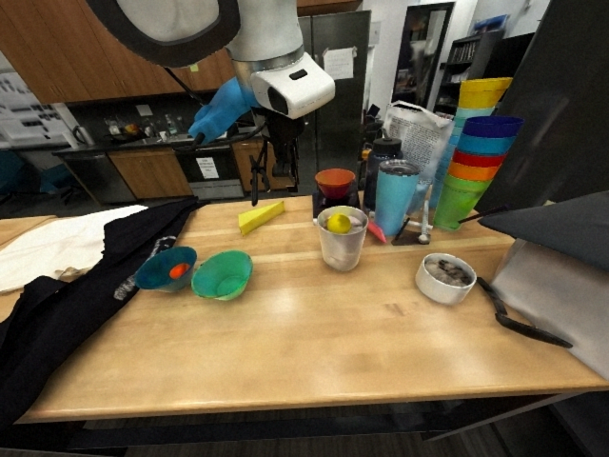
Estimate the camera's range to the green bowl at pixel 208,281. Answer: 411 mm
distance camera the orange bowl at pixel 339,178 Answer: 633 mm
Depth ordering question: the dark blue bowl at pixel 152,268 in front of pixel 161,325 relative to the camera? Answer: Nope
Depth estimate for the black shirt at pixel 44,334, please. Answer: 343 mm
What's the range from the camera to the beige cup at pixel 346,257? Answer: 394 mm
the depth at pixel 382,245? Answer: 490 mm
